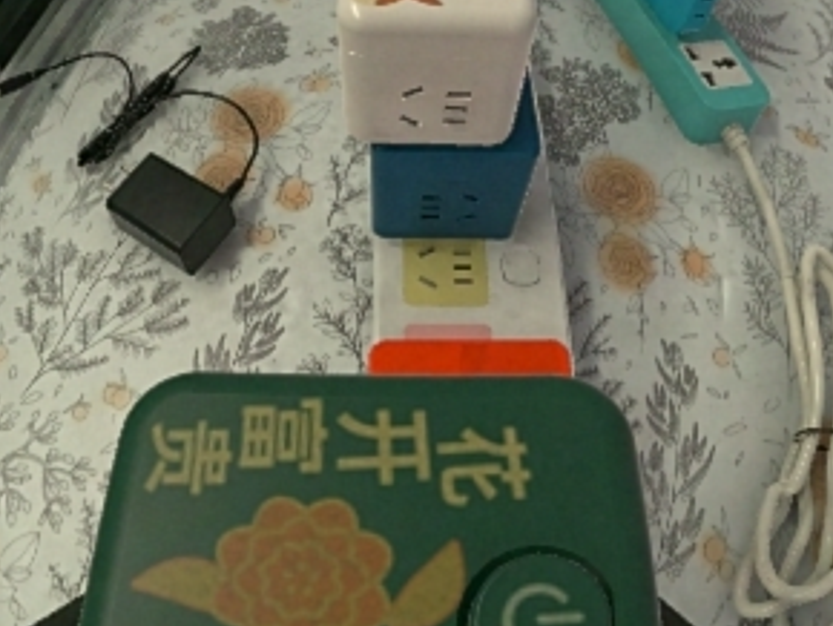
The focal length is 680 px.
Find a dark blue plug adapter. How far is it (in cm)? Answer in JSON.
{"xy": [446, 199], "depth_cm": 24.9}
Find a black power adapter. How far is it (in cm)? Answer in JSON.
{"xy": [176, 199], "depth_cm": 29.3}
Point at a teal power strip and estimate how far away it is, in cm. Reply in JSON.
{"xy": [705, 99], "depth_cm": 31.1}
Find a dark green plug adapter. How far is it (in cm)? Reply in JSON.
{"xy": [297, 595], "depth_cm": 5.7}
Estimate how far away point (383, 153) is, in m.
0.226
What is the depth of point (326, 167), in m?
0.331
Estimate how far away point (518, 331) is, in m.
0.259
